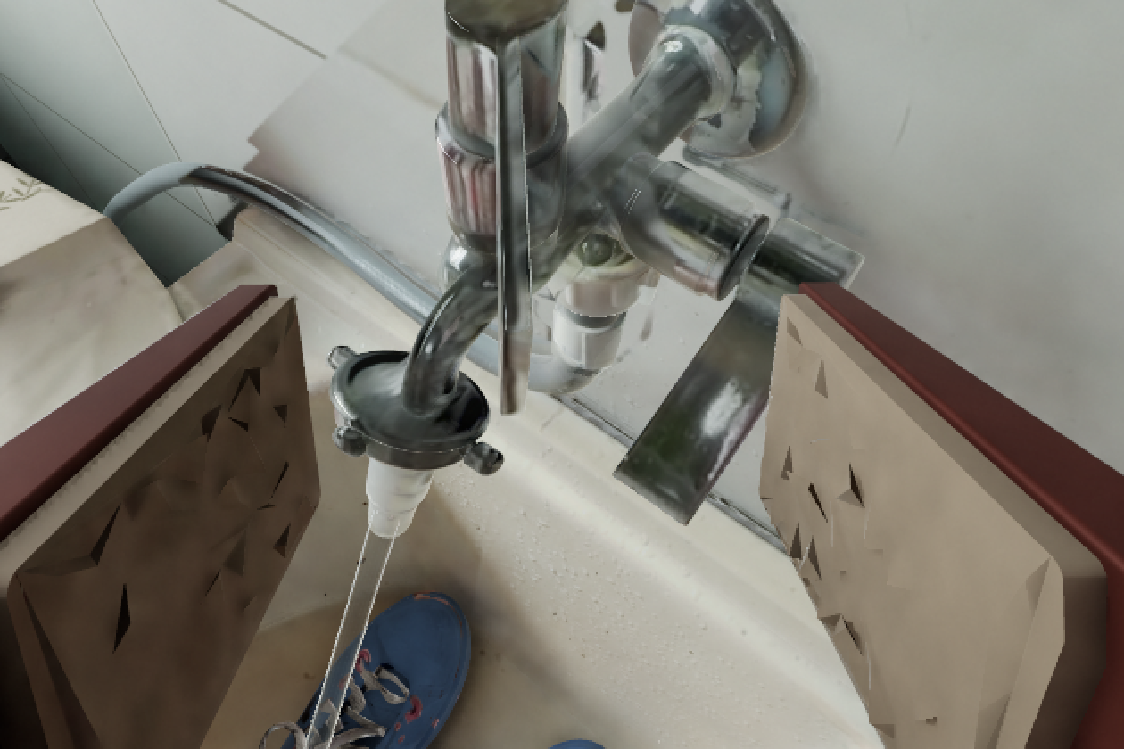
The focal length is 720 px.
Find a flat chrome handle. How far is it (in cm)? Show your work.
Pixel: (703, 411)
Edges: (645, 500), (824, 236)
Apparent size = sqrt((824 - 645)^2 + (500 - 236)^2) = 319 px
True size: about 6.2 cm
Depth = focal length * true size / apparent size = 720 * 6.2 / 319 = 14.0 cm
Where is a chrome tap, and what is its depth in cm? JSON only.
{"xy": [691, 72], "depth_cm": 16.8}
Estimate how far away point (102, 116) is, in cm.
57.1
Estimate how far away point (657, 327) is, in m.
0.278
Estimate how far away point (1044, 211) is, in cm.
15.5
